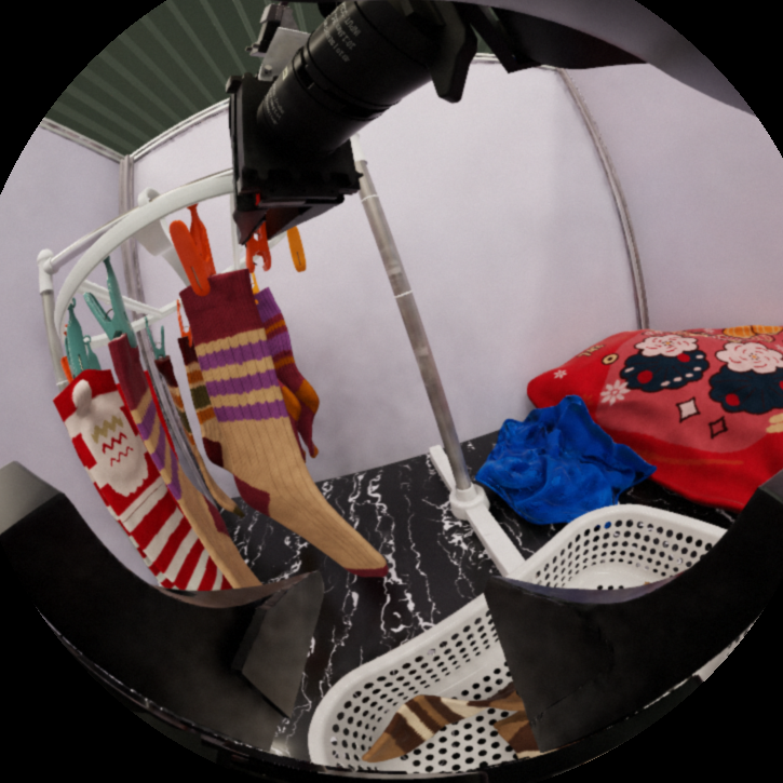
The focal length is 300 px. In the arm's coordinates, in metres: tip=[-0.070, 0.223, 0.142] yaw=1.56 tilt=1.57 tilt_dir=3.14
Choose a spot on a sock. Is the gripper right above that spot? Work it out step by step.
Sock: at (239, 328)
Spot straight below the gripper: (469, 697)
Gap right in the picture ≈ -0.085 m
Gap up in the picture ≈ 0.107 m
Picture right, in the arm's axes = (cos(yaw), sin(yaw)) = (cos(1.56), sin(1.56)) = (0.011, 1.000)
Picture up, in the arm's axes = (-sin(yaw), cos(yaw)) = (-1.000, 0.011)
Move = gap right × picture right + gap up × picture up = -0.085 × (0.011, 1.000) + 0.107 × (-1.000, 0.011) = (-0.108, -0.084) m
Target = tip + move = (-0.070, 0.223) + (-0.108, -0.084) = (-0.178, 0.139) m
Length of the move = √((-0.108)² + (-0.084)²) = 0.137 m
Lined up (within 0.02 m)? 0.137 ≥ 0.02, so no
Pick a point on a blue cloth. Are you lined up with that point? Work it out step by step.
Blue cloth: at (563, 478)
Spot straight below the gripper: (469, 697)
Gap right in the picture ≈ 0.174 m
Gap up in the picture ≈ 0.222 m
Picture right, in the arm's axes = (cos(yaw), sin(yaw)) = (cos(1.56), sin(1.56)) = (0.011, 1.000)
Picture up, in the arm's axes = (-sin(yaw), cos(yaw)) = (-1.000, 0.011)
Move = gap right × picture right + gap up × picture up = 0.174 × (0.011, 1.000) + 0.222 × (-1.000, 0.011) = (-0.220, 0.176) m
Target = tip + move = (-0.070, 0.223) + (-0.220, 0.176) = (-0.290, 0.399) m
Length of the move = √((-0.220)² + 0.176²) = 0.282 m
Lined up (within 0.02 m)? 0.282 ≥ 0.02, so no
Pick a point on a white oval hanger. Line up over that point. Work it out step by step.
White oval hanger: at (196, 267)
Spot straight below the gripper: (469, 697)
Gap right in the picture ≈ -0.100 m
Gap up in the picture ≈ 0.094 m
Picture right, in the arm's axes = (cos(yaw), sin(yaw)) = (cos(1.56), sin(1.56)) = (0.011, 1.000)
Picture up, in the arm's axes = (-sin(yaw), cos(yaw)) = (-1.000, 0.011)
Move = gap right × picture right + gap up × picture up = -0.100 × (0.011, 1.000) + 0.094 × (-1.000, 0.011) = (-0.095, -0.099) m
Target = tip + move = (-0.070, 0.223) + (-0.095, -0.099) = (-0.165, 0.124) m
Length of the move = √((-0.095)² + (-0.099)²) = 0.137 m
Lined up to begin with (within 0.02 m)? 0.137 ≥ 0.02, so no
